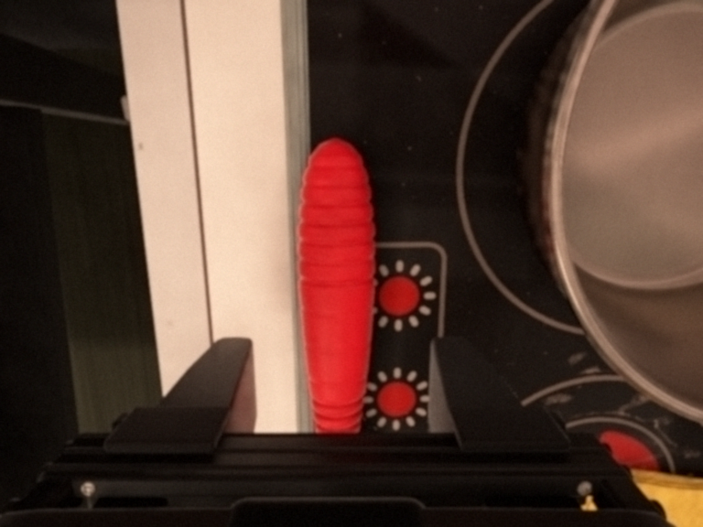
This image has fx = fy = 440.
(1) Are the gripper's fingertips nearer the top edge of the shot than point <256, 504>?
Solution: yes
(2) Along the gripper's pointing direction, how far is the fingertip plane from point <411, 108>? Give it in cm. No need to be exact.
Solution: 2 cm
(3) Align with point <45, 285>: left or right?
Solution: left
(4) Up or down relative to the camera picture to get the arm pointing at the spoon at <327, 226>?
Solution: up
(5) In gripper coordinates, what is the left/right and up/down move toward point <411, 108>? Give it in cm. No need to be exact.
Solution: 2 cm to the right and 7 cm up
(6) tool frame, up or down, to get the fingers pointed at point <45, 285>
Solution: down
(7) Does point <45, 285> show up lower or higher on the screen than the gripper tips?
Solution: higher
